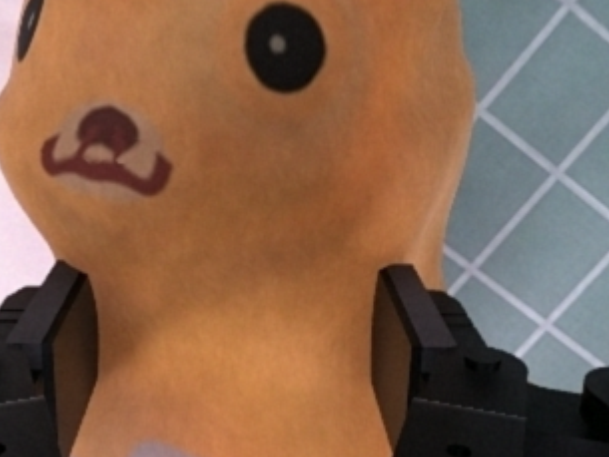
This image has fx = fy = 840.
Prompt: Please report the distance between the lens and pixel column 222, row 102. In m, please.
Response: The estimated depth of pixel column 222, row 102 from the camera is 0.123 metres.

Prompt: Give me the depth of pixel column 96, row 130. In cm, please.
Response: The range from the camera to pixel column 96, row 130 is 12.8 centimetres.

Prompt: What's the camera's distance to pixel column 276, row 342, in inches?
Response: From the lens, pixel column 276, row 342 is about 5.7 inches away.

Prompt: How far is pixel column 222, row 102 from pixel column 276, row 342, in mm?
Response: The vector from pixel column 222, row 102 to pixel column 276, row 342 has a length of 43 millimetres.

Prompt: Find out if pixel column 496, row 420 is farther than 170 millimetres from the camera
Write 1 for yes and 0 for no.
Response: 0

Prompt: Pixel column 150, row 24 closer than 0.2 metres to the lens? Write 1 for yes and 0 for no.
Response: 1

